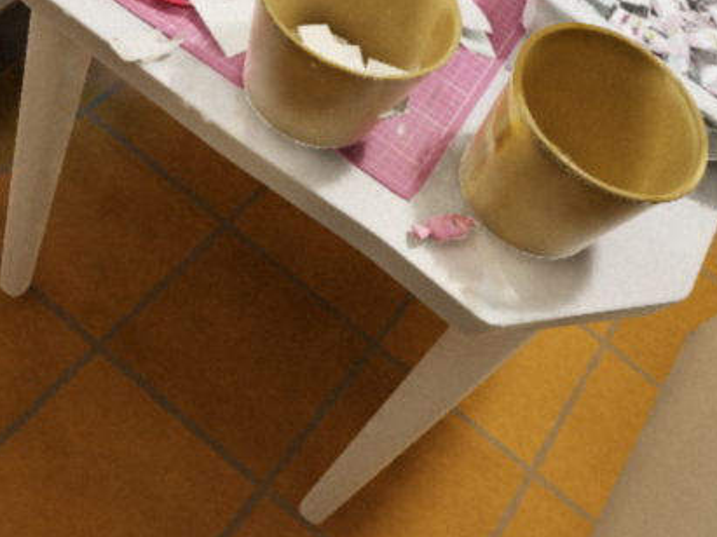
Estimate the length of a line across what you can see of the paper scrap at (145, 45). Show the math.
True size ≈ 5.4 cm
Endpoints: (110, 45), (176, 45)
Size in the image = 176 − 110 = 66 px
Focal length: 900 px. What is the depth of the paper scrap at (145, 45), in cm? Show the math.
Distance from the camera = focal length × true size / size in the image = 900 × 5.4 / 66 = 73.6 cm
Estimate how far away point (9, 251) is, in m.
1.25
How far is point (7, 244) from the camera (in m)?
1.24
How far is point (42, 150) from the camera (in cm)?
103.3
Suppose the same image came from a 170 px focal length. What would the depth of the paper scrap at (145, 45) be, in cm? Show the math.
Distance from the camera = focal length × true size / size in the image = 170 × 5.4 / 66 = 13.9 cm
